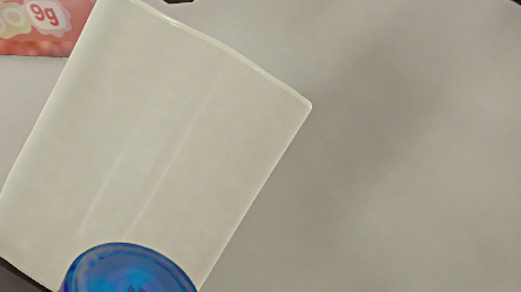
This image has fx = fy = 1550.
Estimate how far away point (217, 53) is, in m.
0.539
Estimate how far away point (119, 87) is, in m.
0.547
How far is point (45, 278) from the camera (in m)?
0.545
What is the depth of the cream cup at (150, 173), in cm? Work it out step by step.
Physical span ≈ 8.3 cm
Edges: (39, 116), (241, 220)
Apparent span = √((241 − 39)² + (220 − 116)²) = 227 px
Depth = focal length × physical span ÷ apparent span = 1550 × 8.3 ÷ 227 = 56.7 cm
